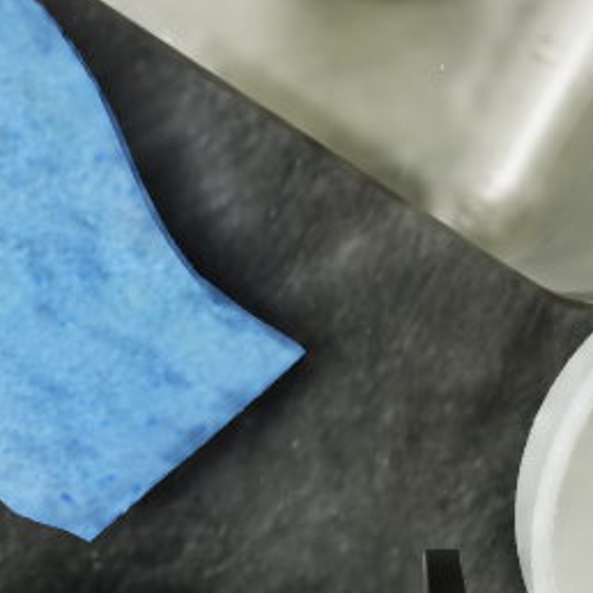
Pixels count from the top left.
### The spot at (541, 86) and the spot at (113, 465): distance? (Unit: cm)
About 26.3 centimeters

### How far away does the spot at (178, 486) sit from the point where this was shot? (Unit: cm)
About 22.4 centimeters

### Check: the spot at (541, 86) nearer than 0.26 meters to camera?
Nope

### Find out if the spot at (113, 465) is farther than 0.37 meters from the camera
Nope

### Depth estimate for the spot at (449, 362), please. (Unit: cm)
About 23.0 centimeters

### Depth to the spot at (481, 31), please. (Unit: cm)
About 37.2 centimeters

